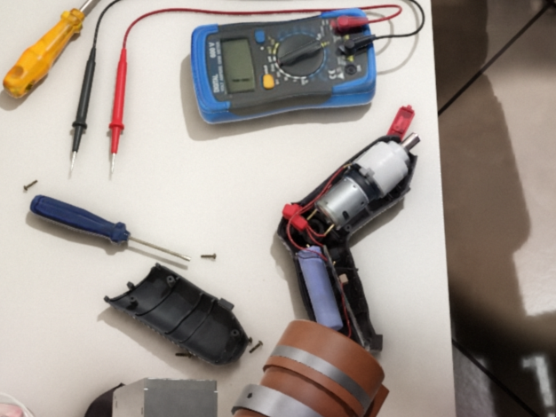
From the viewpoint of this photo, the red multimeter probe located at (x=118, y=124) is 4 feet away.
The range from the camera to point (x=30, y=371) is 4 feet.
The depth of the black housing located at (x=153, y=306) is 4 feet.
